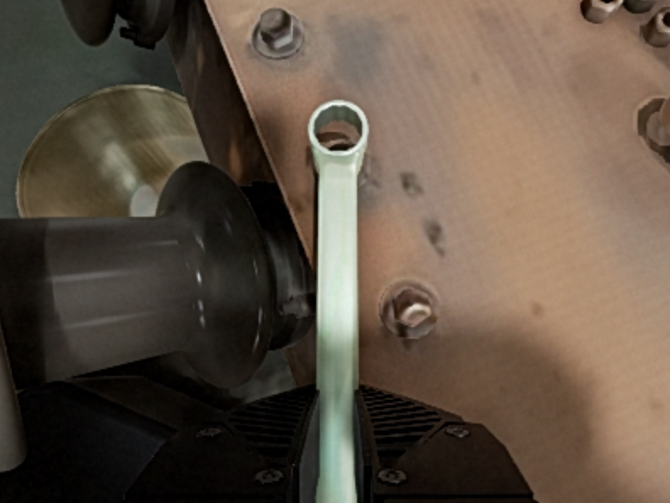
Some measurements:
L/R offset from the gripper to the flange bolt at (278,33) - 2.7 cm left
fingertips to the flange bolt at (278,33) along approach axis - 3.6 cm
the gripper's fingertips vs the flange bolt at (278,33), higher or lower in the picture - lower
